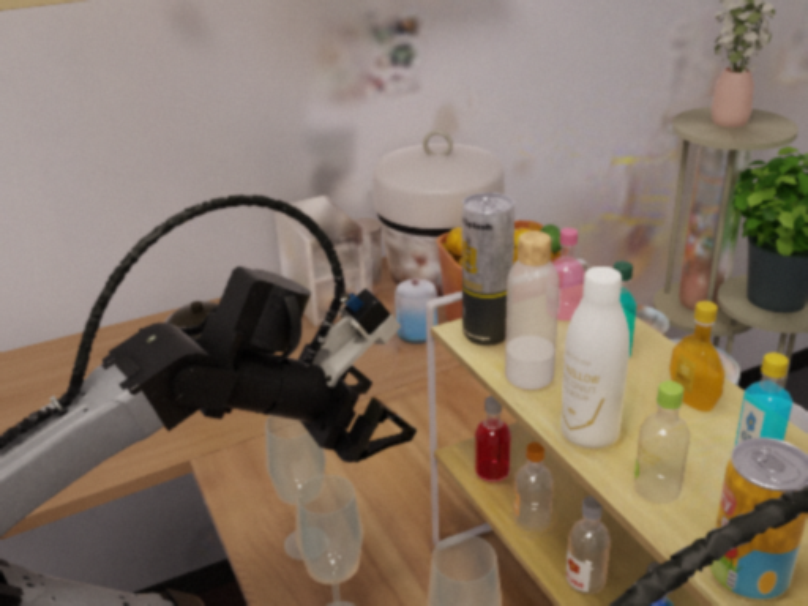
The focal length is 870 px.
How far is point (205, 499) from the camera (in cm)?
123.3
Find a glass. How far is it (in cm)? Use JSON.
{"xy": [322, 556], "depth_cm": 93.2}
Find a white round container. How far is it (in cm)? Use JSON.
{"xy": [453, 174], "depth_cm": 158.9}
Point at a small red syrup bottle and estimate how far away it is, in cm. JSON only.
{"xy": [493, 437], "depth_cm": 95.7}
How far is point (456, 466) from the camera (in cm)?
101.5
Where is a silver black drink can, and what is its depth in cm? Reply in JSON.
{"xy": [482, 272], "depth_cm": 87.1}
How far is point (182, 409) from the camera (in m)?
0.730
